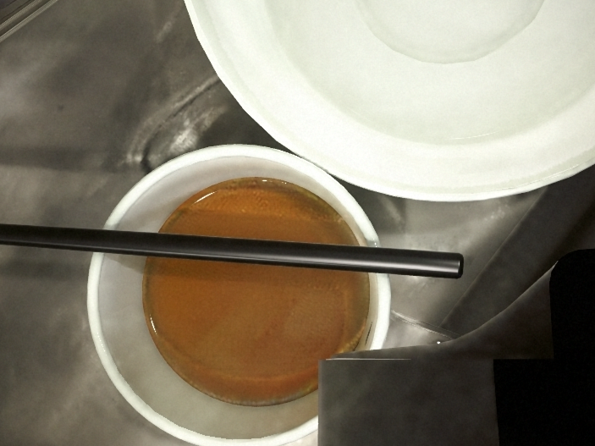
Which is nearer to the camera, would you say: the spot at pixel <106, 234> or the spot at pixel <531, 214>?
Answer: spot at pixel <106, 234>
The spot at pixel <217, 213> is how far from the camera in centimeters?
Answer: 32.8
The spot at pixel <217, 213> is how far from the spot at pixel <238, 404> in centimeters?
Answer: 6.2
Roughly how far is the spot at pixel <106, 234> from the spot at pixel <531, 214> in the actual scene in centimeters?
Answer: 14.8
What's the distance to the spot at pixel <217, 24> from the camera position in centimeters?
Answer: 31.5
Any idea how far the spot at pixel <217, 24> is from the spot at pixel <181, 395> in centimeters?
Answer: 11.7
